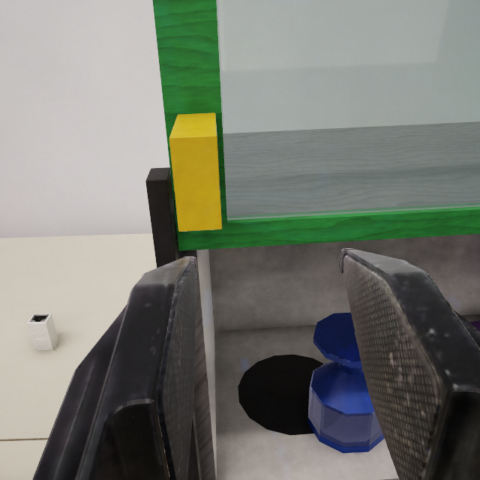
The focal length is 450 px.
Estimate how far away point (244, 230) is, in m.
0.16
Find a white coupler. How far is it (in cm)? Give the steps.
Position in the image: (45, 331)
Opposite edges: (38, 314), (47, 350)
Apparent size = sqrt((47 - 38)^2 + (350 - 314)^2) = 37 px
True size: about 3.8 cm
Depth = focal length * true size / apparent size = 450 * 3.8 / 37 = 46.2 cm
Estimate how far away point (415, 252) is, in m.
0.33
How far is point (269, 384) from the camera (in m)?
0.30
